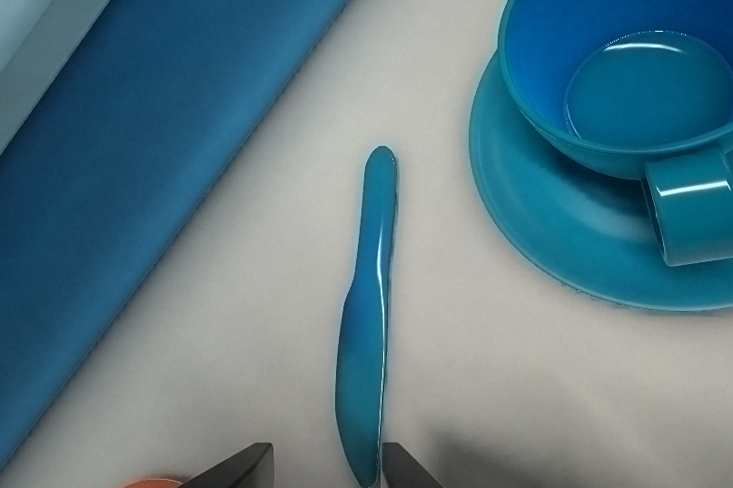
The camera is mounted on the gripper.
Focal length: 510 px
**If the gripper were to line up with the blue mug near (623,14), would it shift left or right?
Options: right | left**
right

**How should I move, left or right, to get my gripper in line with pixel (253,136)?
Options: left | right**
left

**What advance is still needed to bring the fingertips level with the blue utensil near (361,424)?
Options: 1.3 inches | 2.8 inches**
1.3 inches

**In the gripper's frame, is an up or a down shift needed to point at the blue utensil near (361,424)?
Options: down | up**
down

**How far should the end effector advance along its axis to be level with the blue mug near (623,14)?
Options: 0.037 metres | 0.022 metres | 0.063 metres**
0.037 metres

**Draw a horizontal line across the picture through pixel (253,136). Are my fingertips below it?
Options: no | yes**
yes

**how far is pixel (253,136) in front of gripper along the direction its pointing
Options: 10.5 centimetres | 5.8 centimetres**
10.5 centimetres

